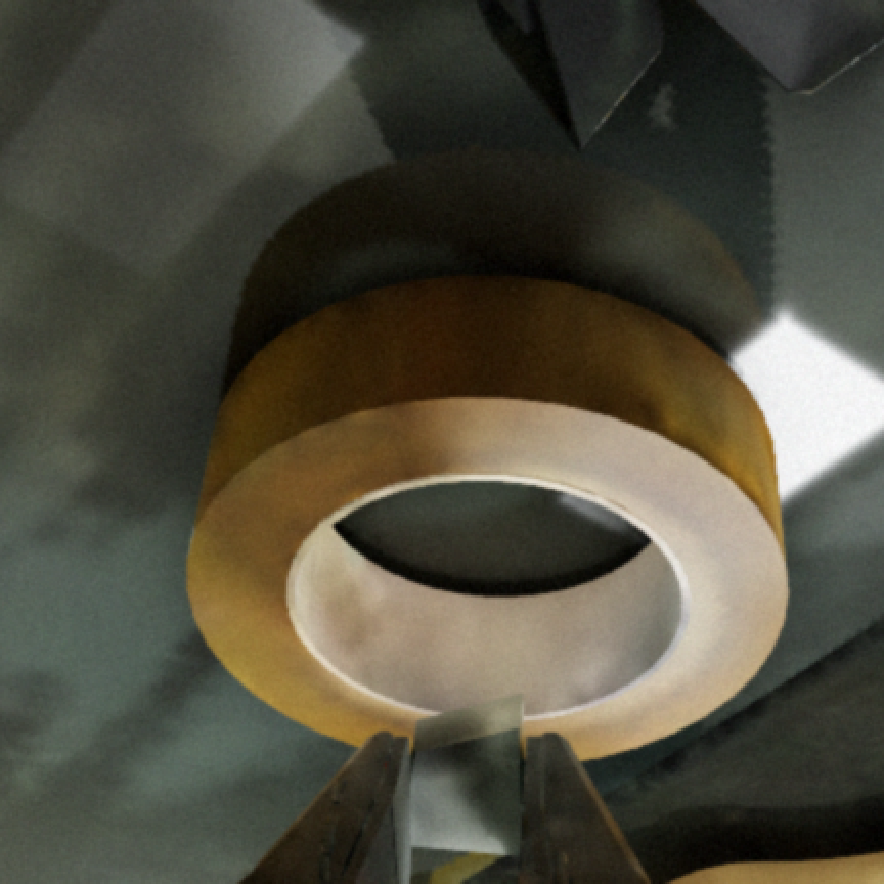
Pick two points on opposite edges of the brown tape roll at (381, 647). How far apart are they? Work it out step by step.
Actual size: about 4.7 cm
Edge pixels: (198, 500), (783, 531)
Apparent size = sqrt((783 - 198)^2 + (531 - 500)^2) = 586 px
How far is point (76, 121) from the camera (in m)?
0.133
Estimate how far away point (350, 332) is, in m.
0.141
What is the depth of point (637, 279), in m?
0.145
